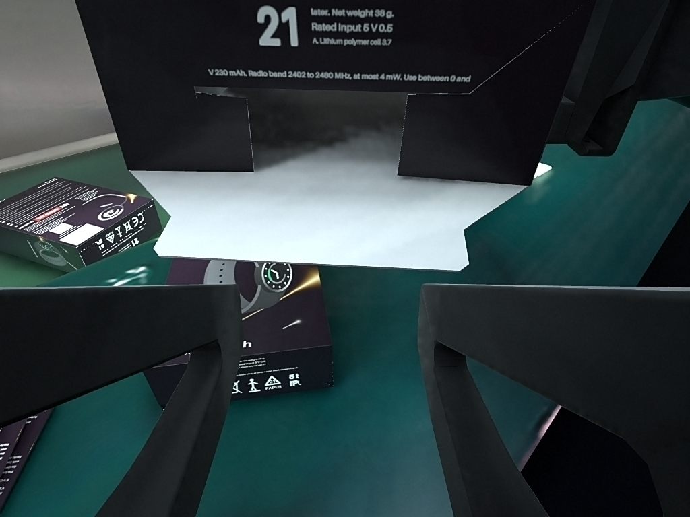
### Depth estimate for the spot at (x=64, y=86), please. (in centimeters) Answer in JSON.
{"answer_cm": 69.0}

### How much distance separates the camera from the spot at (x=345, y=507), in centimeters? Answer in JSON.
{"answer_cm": 19.2}

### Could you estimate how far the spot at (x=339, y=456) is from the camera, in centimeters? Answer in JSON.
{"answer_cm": 21.2}

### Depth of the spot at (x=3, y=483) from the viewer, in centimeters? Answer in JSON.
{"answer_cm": 19.6}

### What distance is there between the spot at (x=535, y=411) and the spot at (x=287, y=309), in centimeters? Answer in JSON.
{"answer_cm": 15.9}

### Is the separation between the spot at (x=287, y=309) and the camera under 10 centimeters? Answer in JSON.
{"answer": false}

